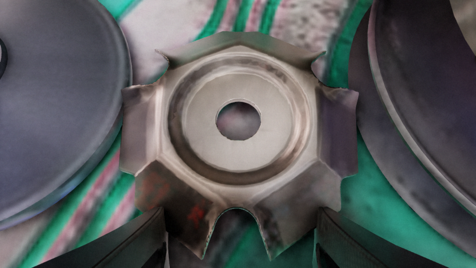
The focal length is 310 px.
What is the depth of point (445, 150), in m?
0.095
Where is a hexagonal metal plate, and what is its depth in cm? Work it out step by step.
Position in the image: (320, 141)
Edge pixels: (120, 142), (357, 148)
Apparent size = √((357 − 120)² + (148 − 142)²) = 237 px
Physical size ≈ 8.3 cm
Distance = focal length × physical size ÷ apparent size = 310 × 8.3 ÷ 237 = 10.9 cm
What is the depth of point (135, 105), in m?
0.113
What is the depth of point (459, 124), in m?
0.100
